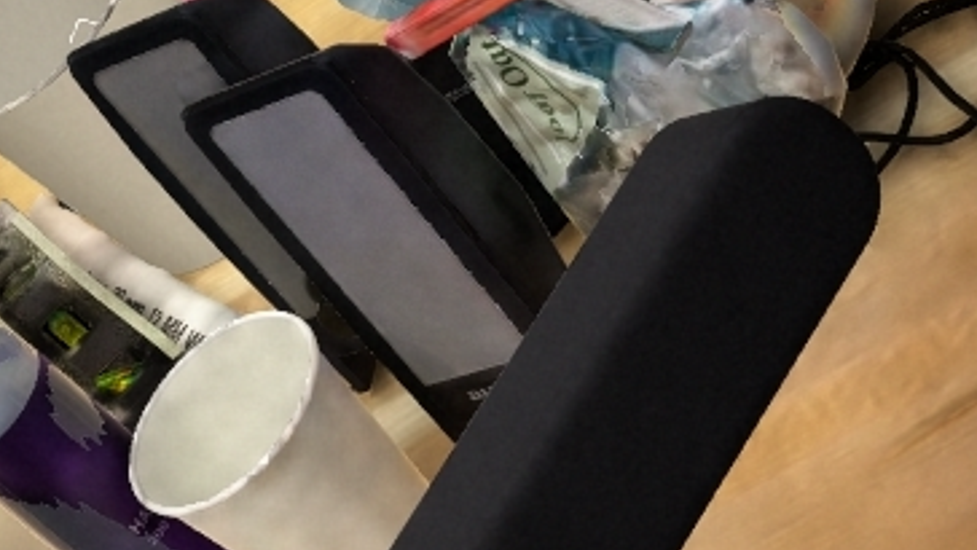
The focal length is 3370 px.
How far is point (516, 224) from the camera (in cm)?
108.5
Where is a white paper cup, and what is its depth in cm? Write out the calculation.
Location: (301, 503)
Endpoints: (223, 546), (335, 370)
Size in pixels = √((335 − 223)² + (546 − 370)²) = 209 px
True size ≈ 6.8 cm
Distance = focal length × true size / size in pixels = 3370 × 6.8 / 209 = 109.6 cm
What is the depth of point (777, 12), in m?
1.05
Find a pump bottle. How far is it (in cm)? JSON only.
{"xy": [1, 390], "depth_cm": 108.9}
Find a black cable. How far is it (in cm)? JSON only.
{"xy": [897, 140], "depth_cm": 109.3}
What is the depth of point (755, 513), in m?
1.04
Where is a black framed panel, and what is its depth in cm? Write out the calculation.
Location: (444, 232)
Endpoints: (314, 281), (481, 139)
Size in pixels = √((481 − 314)² + (281 − 139)²) = 219 px
True size ≈ 7.2 cm
Distance = focal length × true size / size in pixels = 3370 × 7.2 / 219 = 110.8 cm
